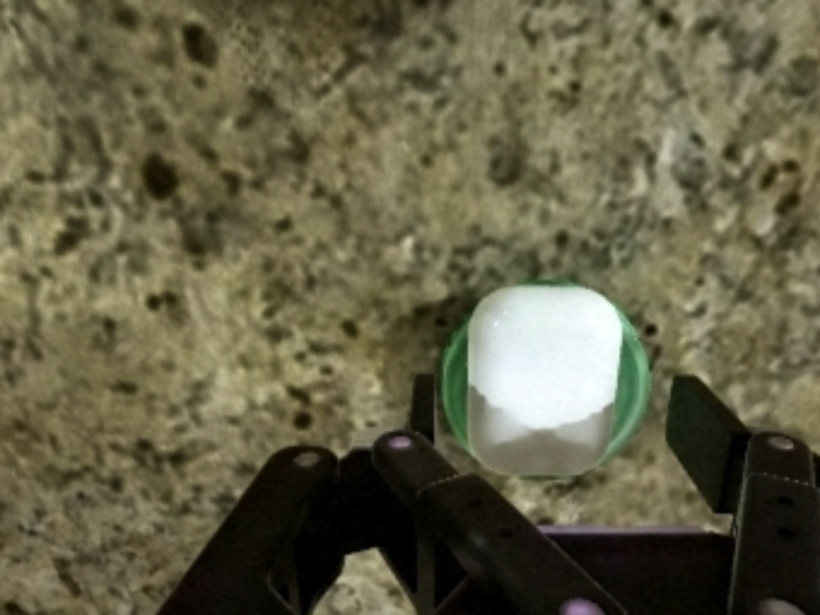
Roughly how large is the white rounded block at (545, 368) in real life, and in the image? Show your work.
Physical size ≈ 5.6 cm
Edge pixels: (545, 287), (545, 475)
Size in pixels = 475 - 287 = 188 px
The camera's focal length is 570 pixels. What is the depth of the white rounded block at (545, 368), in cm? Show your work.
Distance from the camera = focal length × physical size / size in pixels = 570 × 5.6 / 188 = 17.0 cm
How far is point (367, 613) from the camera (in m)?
0.238
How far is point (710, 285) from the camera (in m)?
0.191
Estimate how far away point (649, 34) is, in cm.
16.6
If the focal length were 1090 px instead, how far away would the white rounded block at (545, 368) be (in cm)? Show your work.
Distance from the camera = focal length × physical size / size in pixels = 1090 × 5.6 / 188 = 32.5 cm
